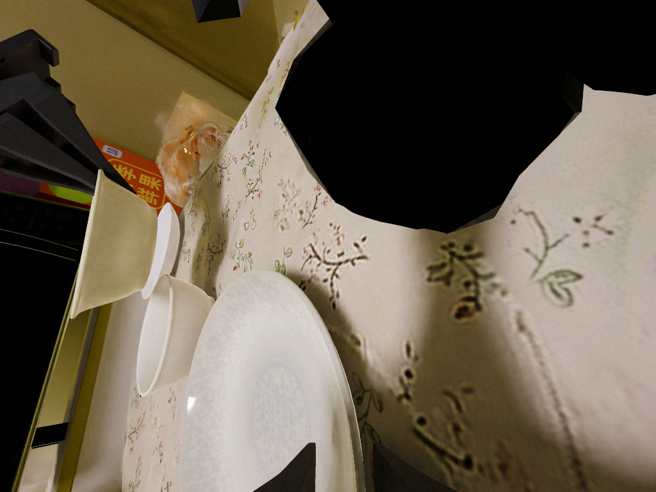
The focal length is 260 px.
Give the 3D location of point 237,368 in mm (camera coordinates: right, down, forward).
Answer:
(-67, 90, 191)

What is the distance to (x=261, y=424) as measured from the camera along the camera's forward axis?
0.161 meters

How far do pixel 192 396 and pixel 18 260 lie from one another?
1.413 feet

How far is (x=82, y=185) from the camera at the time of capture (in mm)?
205

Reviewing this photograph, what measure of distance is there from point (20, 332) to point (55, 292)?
0.213 feet

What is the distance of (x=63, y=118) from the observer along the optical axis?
17.5cm

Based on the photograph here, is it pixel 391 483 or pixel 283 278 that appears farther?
pixel 283 278

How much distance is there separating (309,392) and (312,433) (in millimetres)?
18

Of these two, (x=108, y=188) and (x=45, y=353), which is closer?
(x=108, y=188)

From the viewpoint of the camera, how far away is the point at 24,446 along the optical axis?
1.050 feet

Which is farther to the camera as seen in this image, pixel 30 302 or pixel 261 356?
pixel 30 302

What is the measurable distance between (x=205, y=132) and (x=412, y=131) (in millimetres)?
744

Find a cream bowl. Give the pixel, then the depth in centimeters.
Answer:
[106, 257], 16.8 centimeters

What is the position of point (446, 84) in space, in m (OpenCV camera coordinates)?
(0.010, -0.014, 0.023)

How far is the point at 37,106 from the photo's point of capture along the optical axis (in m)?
0.164

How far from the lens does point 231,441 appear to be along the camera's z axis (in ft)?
0.580

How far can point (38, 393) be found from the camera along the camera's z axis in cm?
34.7

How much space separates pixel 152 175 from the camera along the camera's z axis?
0.760m
